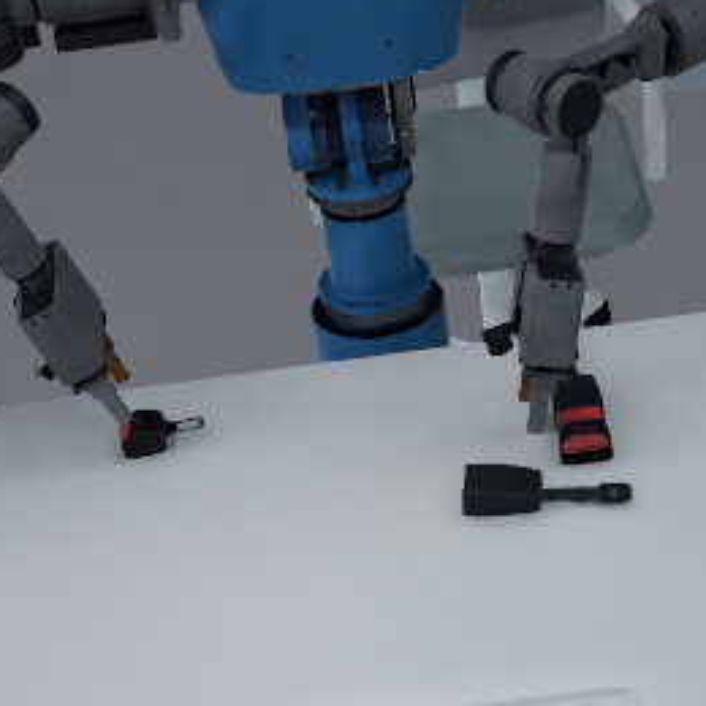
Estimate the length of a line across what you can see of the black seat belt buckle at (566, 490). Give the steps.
Physical size ≈ 16.3 cm
Edge pixels: (461, 490), (632, 490)
Size in pixels = 632 - 461 = 171 px
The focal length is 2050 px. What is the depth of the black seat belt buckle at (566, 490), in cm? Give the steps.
Distance = focal length · physical size / size in pixels = 2050 · 16.3 / 171 = 195.4 cm
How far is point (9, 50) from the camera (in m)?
2.231
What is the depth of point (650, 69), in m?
1.909
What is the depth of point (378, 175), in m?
2.331
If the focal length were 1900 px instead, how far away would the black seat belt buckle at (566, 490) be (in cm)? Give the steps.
Distance = focal length · physical size / size in pixels = 1900 · 16.3 / 171 = 181.1 cm
